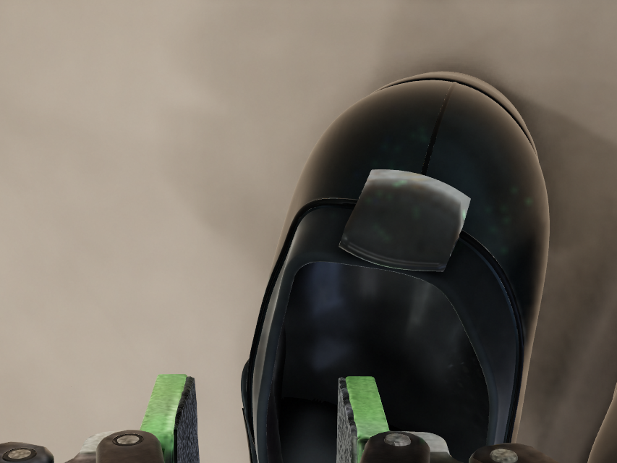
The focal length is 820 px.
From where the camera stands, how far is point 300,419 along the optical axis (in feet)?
0.98

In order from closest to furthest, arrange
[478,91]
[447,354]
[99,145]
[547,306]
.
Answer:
[478,91] → [447,354] → [547,306] → [99,145]

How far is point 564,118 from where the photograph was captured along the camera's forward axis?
25.1cm

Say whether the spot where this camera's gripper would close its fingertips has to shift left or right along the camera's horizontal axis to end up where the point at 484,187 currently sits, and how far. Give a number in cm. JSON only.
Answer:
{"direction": "right", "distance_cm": 4.9}

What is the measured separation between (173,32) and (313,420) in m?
0.14

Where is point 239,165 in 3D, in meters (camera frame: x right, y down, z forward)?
(-0.024, -0.023, 0.286)

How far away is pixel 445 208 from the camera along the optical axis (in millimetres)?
175

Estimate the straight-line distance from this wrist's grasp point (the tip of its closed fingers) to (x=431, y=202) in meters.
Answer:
0.07

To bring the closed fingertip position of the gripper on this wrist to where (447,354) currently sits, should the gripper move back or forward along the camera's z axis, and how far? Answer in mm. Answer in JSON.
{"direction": "forward", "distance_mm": 53}

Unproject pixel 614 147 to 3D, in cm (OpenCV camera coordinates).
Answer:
(9.2, -2.5, 25.1)

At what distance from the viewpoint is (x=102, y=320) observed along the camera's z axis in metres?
0.33

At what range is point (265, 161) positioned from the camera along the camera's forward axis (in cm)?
28.3

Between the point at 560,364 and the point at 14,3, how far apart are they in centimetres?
22.6

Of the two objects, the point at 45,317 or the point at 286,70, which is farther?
the point at 45,317

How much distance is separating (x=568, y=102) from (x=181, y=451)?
15.6 centimetres

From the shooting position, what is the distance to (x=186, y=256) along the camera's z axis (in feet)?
1.00

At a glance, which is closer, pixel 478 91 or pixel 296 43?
pixel 478 91

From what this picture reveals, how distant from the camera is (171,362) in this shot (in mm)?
327

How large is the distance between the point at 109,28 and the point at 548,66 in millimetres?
144

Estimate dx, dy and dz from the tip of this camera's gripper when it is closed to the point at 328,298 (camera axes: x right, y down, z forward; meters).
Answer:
(0.016, -0.025, 0.053)

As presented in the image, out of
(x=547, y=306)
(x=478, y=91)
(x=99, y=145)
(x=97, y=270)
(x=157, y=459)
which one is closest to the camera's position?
(x=157, y=459)

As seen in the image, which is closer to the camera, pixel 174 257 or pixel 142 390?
pixel 174 257

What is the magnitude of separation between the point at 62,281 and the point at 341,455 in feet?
0.59

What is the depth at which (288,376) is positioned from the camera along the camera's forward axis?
0.28m

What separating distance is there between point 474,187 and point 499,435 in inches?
2.51

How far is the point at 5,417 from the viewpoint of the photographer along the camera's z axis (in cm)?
36.4

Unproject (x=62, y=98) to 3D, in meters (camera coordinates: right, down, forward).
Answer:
(-0.089, -0.048, 0.294)
